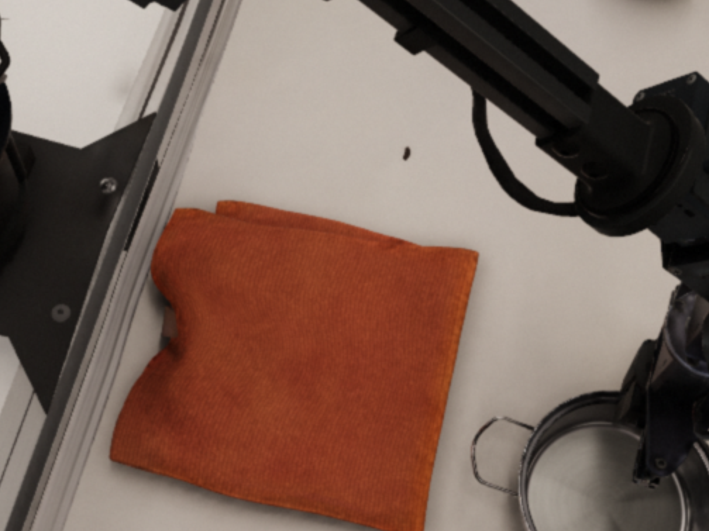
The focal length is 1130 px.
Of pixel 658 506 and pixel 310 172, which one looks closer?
pixel 658 506

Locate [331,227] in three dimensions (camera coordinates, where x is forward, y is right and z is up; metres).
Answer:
(0.607, -0.012, 0.020)

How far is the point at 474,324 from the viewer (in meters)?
0.595

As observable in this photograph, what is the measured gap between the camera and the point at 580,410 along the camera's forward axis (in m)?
0.556

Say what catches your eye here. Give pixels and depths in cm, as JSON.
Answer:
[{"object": "orange cloth", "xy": [278, 341], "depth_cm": 57.0}]

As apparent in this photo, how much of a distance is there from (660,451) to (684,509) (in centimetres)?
9.1

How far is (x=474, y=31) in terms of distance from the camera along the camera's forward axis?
0.321 meters

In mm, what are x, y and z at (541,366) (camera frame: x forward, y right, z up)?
(588, 98, -53)

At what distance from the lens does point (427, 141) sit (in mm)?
637

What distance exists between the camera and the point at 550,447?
0.569 meters

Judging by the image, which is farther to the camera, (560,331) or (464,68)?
(560,331)

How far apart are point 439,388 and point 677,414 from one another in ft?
0.410

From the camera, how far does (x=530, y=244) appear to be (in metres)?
0.616

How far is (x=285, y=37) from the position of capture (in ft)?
2.159

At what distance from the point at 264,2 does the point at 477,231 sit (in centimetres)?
18.9

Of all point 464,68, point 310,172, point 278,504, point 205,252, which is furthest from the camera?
point 310,172

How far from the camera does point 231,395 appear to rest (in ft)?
1.829

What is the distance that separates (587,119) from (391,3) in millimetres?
72
